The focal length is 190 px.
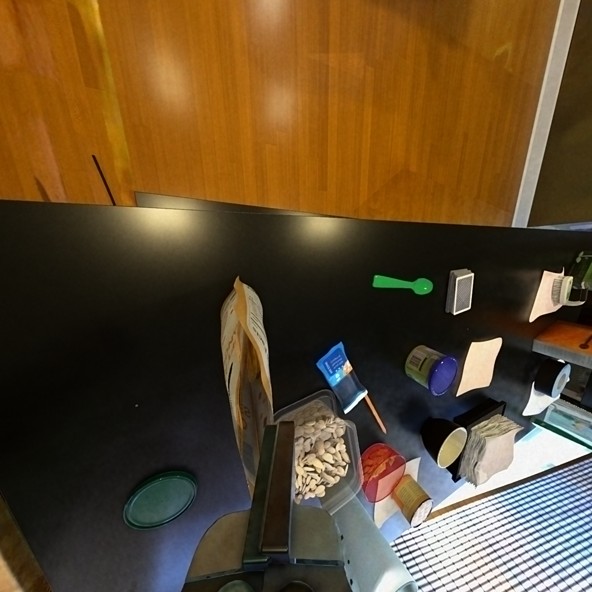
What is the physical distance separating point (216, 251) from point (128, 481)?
333 mm

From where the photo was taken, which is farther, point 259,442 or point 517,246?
point 517,246

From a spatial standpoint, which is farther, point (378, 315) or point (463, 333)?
point (463, 333)

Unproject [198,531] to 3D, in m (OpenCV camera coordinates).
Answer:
(-0.162, 0.391, 0.312)

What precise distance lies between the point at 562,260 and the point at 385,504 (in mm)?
997

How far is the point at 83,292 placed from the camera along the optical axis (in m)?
0.198

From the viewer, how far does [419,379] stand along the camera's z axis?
0.406m

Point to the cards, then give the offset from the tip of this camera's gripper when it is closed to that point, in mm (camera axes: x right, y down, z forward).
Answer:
[462,287], offset (390, -82, 351)

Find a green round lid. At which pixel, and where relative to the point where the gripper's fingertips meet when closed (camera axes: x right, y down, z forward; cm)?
(143, 508), offset (-20.8, 23.5, 18.3)

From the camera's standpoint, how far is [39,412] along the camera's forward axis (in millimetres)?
204

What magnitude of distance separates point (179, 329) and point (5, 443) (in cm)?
19.9

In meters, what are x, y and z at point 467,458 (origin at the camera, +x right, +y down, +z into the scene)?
(0.525, 0.495, 0.572)

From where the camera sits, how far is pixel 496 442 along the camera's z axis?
21.45 inches

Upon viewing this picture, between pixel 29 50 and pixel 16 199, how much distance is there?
46.1cm

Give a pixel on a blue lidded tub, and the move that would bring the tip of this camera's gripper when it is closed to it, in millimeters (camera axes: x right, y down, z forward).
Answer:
(422,370), offset (274, 95, 318)

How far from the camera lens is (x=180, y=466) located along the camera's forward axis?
277 millimetres

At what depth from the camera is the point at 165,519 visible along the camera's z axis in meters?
0.279

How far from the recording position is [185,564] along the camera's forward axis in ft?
1.034

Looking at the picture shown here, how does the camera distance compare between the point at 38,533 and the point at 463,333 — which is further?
the point at 463,333

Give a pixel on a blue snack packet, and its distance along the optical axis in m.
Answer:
(336, 371), 0.338 m

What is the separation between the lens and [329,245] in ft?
0.976
